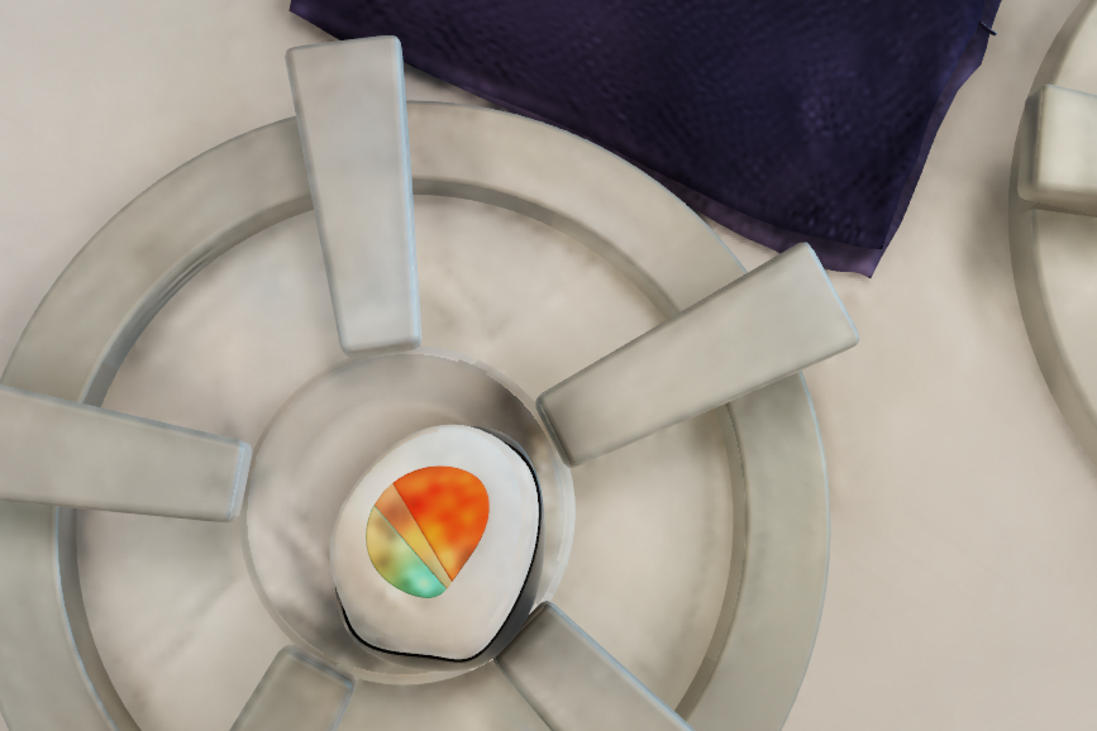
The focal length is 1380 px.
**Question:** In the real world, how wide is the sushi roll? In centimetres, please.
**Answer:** 2.9

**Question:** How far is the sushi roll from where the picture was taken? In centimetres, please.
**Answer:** 17.6

